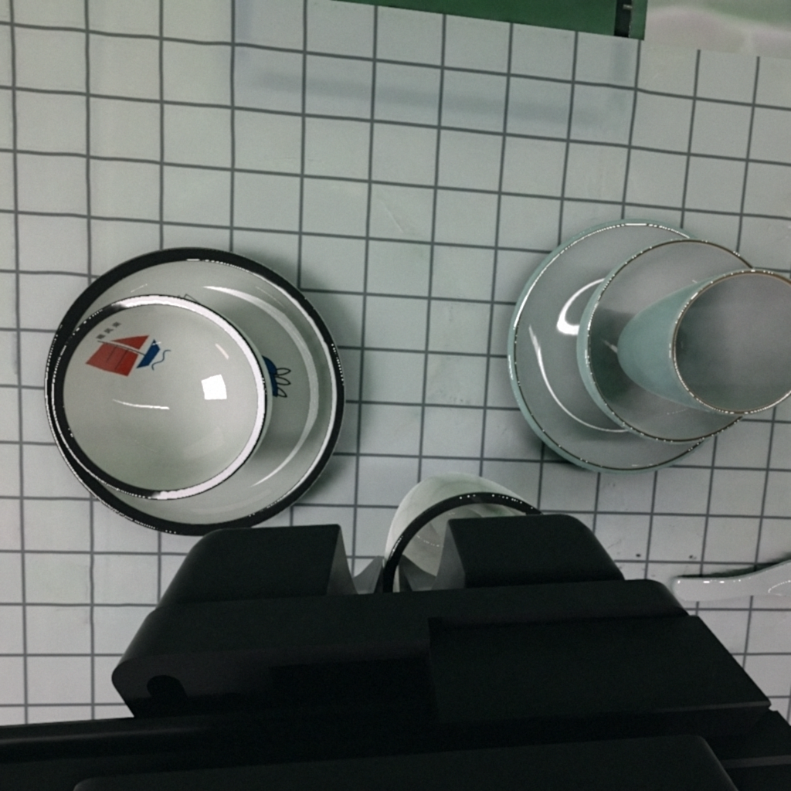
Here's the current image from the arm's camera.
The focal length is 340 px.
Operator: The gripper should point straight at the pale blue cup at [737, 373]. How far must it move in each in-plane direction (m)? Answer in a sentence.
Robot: Before approaching the pale blue cup at [737, 373], the arm must first move 0.210m right and 0.055m up.
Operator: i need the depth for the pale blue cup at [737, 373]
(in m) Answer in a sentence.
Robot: Seen from the camera, the pale blue cup at [737, 373] lies at a depth of 0.204m.
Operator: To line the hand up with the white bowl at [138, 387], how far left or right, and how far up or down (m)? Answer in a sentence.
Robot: Aiming the tool tip at the white bowl at [138, 387] without moving forward requires 0.157m left and 0.042m up.
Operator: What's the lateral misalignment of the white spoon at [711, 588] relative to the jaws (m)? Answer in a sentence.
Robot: The off-center distance of the white spoon at [711, 588] from the gripper centerline is 0.252m right.
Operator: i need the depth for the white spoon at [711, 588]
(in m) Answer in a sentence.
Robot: Along the camera's viewing axis, the white spoon at [711, 588] is 0.267m out.
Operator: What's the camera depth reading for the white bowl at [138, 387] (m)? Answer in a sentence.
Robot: Relative to the camera, the white bowl at [138, 387] sits at a depth of 0.219m.
